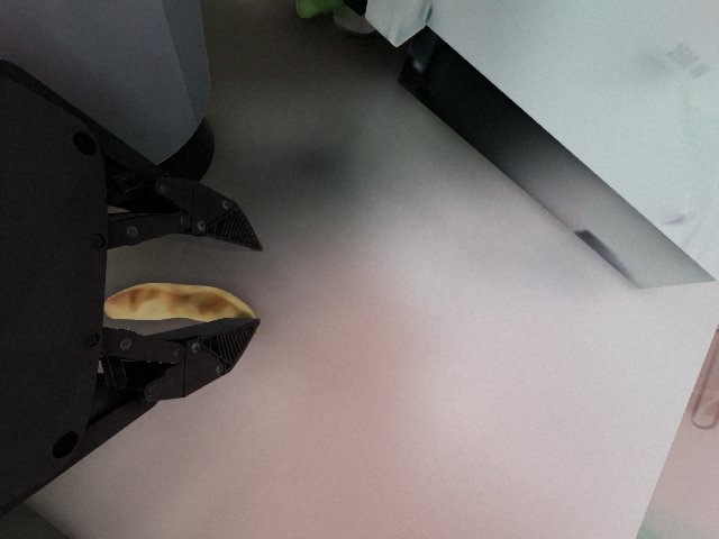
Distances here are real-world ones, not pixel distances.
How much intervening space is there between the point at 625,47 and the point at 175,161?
1.064 feet

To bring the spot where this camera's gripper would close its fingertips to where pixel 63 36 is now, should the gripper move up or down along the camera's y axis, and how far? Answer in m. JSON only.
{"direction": "up", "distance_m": 0.090}

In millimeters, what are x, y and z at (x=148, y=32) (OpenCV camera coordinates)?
(-89, -101, 111)

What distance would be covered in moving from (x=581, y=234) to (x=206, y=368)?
1.303ft

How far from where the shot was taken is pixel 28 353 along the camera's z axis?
52mm

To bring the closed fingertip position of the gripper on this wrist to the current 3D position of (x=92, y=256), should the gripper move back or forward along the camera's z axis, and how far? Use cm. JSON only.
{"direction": "back", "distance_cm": 12.8}

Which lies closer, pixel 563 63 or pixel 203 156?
pixel 563 63

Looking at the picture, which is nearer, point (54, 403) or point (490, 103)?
point (54, 403)

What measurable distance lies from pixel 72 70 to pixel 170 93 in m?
0.049

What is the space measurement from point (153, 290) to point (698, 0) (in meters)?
0.381

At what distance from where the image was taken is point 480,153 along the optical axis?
1.045ft

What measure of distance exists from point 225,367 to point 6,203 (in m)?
0.116

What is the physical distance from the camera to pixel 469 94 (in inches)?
10.83

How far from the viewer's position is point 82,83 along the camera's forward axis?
10.5 centimetres

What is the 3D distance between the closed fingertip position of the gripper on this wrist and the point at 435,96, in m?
0.290

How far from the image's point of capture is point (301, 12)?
308 mm

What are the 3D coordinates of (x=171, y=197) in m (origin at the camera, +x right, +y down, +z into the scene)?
(-0.076, -0.029, 0.106)

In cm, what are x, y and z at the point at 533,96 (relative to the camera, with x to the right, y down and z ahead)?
(14.5, -14.5, 21.9)

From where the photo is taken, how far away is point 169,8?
0.378 ft

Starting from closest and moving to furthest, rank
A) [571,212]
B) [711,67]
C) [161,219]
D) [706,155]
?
[161,219], [711,67], [706,155], [571,212]

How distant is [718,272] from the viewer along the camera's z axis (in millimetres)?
228

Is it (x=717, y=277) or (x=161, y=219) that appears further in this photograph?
(x=717, y=277)

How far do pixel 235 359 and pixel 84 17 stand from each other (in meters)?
0.155

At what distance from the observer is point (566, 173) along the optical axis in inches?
10.73

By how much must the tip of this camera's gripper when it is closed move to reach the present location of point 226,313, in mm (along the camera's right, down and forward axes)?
(-23, 24, 18)

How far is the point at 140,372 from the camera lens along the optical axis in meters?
0.105

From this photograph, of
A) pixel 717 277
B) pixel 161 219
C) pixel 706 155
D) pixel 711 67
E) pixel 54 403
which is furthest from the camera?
pixel 717 277
